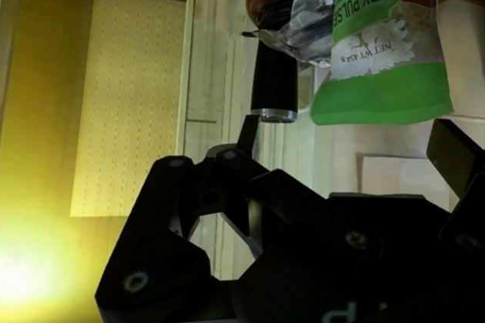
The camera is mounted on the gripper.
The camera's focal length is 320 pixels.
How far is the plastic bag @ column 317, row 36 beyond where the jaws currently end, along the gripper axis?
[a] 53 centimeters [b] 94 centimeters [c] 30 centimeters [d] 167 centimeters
c
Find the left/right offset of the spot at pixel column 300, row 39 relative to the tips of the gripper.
Left 1 centimeter
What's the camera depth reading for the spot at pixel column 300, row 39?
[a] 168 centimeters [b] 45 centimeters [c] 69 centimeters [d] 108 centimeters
b
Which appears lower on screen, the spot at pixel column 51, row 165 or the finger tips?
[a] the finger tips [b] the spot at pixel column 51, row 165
b
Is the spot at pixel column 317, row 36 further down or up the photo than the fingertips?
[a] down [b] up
b
